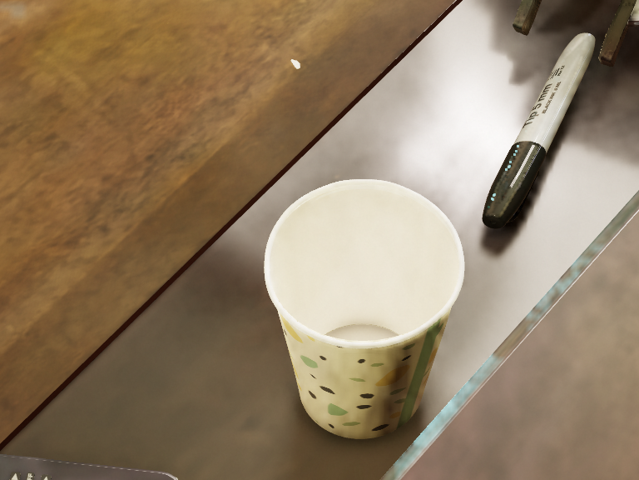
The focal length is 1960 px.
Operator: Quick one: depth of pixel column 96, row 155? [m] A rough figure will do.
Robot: 1.05 meters
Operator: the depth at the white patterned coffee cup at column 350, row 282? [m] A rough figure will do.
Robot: 0.94 meters
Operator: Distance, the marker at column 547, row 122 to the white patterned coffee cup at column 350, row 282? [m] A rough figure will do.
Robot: 0.16 meters
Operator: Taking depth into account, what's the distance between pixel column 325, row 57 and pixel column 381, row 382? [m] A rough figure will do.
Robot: 0.26 meters
